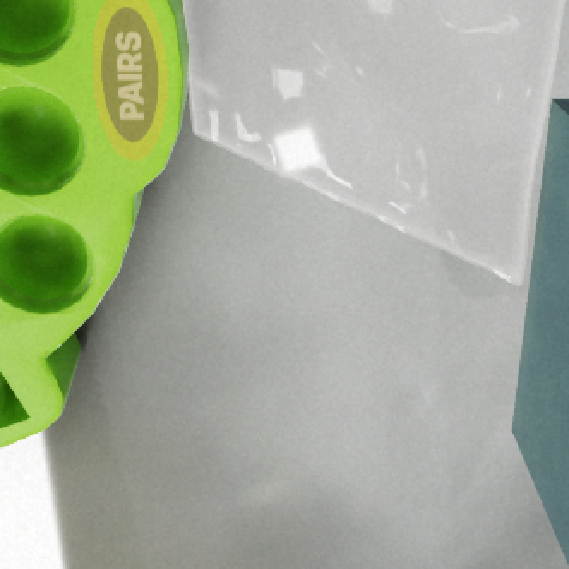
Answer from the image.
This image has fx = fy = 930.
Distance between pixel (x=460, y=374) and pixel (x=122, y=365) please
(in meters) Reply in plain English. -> Straight-line distance, pixel (x=460, y=374) to pixel (x=122, y=365): 0.066 m.
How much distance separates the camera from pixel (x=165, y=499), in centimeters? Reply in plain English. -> From the viewpoint of this photo, pixel (x=165, y=499) is 20.0 cm away.
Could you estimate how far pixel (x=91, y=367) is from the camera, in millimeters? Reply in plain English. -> Looking through the camera, pixel (x=91, y=367) is about 184 mm away.
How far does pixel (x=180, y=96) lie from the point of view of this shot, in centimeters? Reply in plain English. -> From where the picture was taken, pixel (x=180, y=96) is about 14.2 cm away.
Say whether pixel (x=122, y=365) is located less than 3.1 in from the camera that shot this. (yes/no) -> no
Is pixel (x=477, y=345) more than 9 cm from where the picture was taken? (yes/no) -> yes
